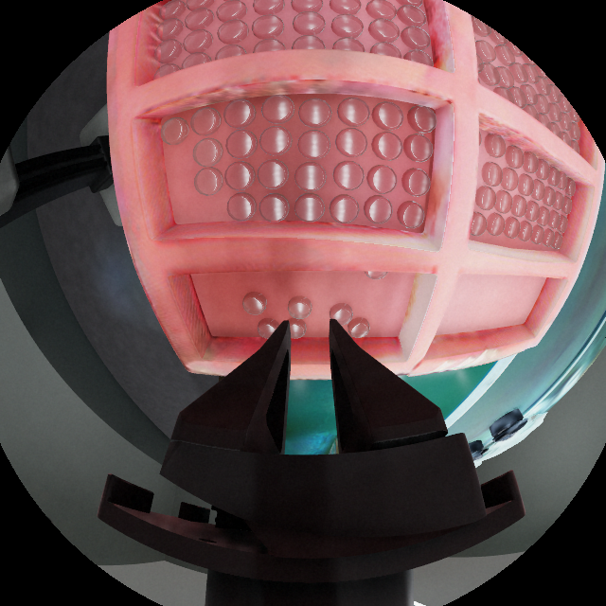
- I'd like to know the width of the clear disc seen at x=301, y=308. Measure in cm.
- 1.4 centimetres
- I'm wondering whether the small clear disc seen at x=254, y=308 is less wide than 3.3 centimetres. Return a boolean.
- True
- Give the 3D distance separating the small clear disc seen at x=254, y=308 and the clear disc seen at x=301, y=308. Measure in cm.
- 2.8 centimetres
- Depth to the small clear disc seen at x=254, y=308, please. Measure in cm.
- 13.2 centimetres
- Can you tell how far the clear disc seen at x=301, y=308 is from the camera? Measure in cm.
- 13.2 centimetres
